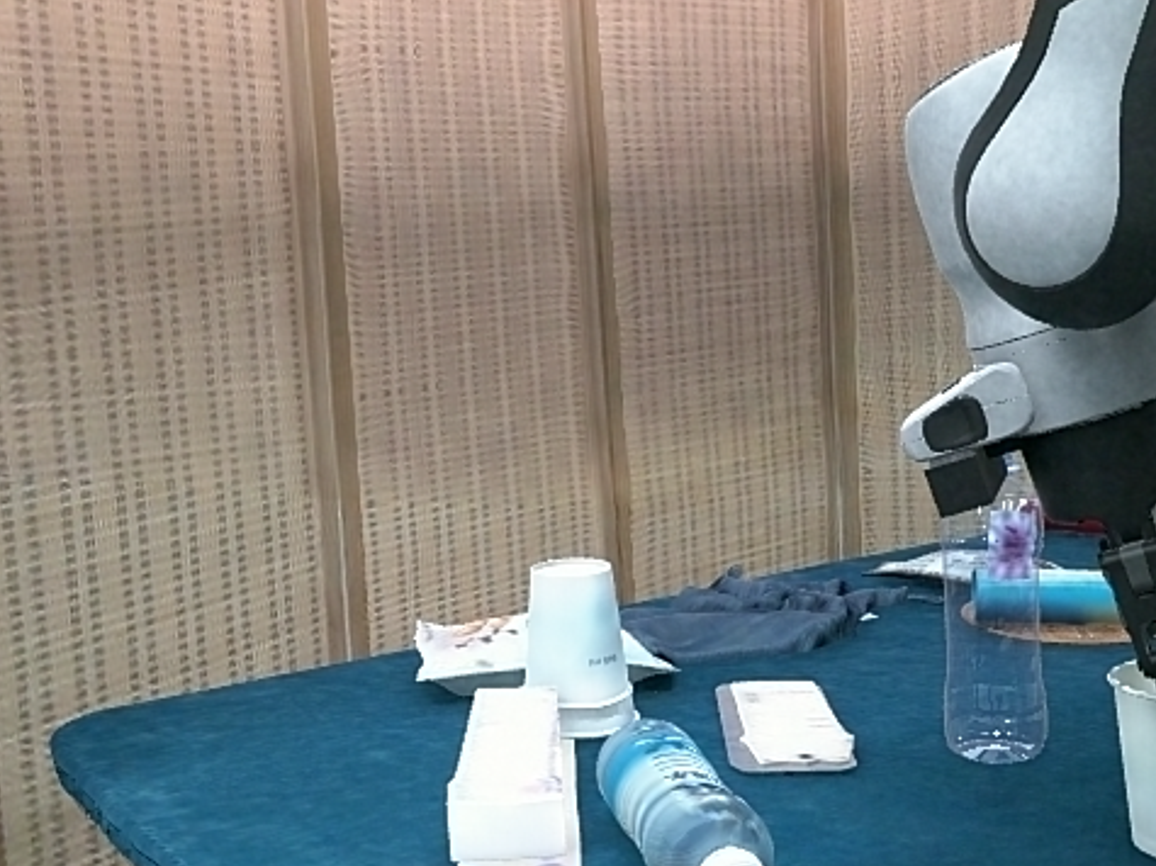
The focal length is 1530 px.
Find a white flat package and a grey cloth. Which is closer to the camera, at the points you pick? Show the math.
White flat package: pixel (758, 735), depth ≈ 94.1 cm
Grey cloth: pixel (687, 631), depth ≈ 116.4 cm
Compare the depths: 94.1 < 116.4
Closer to the camera: white flat package
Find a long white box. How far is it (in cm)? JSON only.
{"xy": [514, 757], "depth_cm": 84.9}
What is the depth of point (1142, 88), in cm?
57.4
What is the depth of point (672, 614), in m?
1.21
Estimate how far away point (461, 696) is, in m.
1.08
